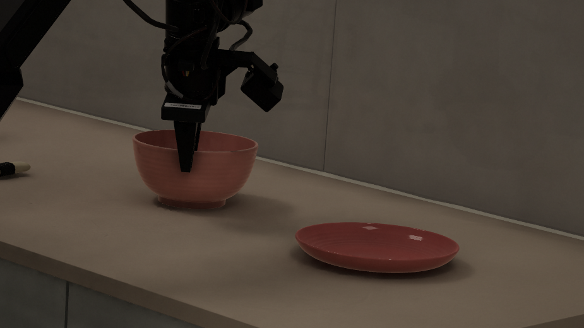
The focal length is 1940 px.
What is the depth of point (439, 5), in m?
2.356
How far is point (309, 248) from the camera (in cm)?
200.6
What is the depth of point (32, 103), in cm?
295.1
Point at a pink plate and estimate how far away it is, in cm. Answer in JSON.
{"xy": [336, 247], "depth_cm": 208.8}
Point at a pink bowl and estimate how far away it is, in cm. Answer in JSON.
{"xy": [216, 173], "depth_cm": 222.1}
